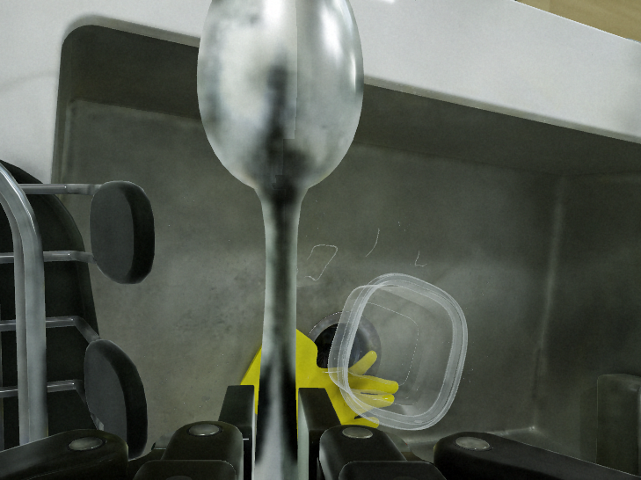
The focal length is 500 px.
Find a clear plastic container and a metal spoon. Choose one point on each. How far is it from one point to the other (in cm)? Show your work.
Clear plastic container: pixel (386, 340), depth ~ 65.5 cm
Metal spoon: pixel (302, 123), depth ~ 10.8 cm
Offset across the image ~ 22.9 cm
Depth offset = 65.5 - 10.8 = 54.7 cm
Distance = sqrt(offset across the image**2 + depth offset**2) = sqrt(22.9**2 + 54.7**2) = 59.3 cm
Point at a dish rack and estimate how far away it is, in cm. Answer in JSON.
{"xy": [120, 376], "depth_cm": 16.8}
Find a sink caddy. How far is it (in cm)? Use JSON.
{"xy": [612, 389], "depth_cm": 62.1}
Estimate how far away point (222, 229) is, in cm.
56.6
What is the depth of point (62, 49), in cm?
31.0
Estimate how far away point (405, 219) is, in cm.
66.0
